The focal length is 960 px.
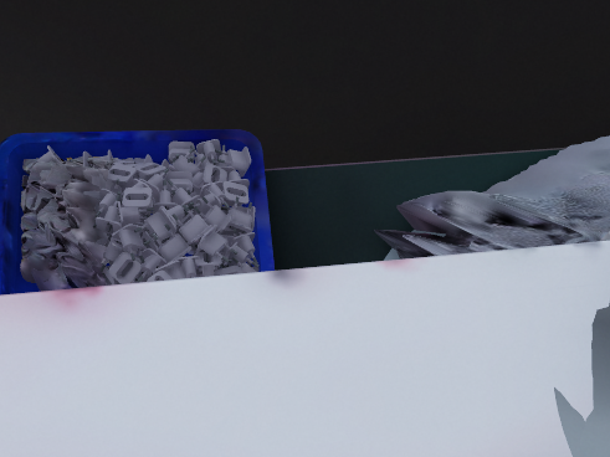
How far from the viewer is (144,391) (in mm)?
662

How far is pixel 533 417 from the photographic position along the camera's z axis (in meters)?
0.679

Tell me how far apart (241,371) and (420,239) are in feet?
1.967

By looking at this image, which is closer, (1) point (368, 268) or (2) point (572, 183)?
(1) point (368, 268)

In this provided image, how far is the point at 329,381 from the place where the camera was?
67.9 centimetres

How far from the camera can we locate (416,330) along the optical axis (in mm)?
706

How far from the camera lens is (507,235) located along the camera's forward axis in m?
1.256

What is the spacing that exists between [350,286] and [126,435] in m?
0.198

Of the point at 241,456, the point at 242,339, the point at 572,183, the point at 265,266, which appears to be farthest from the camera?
the point at 572,183

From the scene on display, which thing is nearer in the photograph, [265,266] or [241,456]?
[241,456]

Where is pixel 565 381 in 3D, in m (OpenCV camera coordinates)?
(0.191, 0.112, 0.696)

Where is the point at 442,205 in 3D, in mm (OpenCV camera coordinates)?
(177, -29, 1231)

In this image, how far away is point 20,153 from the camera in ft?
4.136

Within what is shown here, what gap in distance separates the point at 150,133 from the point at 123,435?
699 mm

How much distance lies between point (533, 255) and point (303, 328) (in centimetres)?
19.5

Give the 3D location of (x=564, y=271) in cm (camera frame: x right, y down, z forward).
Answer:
(20.3, 3.3, 74.5)

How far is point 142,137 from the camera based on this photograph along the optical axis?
128.0 cm

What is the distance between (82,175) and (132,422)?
0.614 meters

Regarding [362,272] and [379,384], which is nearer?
[379,384]

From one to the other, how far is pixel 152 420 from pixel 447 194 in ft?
2.215

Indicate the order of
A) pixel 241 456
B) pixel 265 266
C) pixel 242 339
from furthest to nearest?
1. pixel 265 266
2. pixel 242 339
3. pixel 241 456

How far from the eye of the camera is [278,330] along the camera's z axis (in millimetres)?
696

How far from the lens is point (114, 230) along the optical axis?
45.93 inches
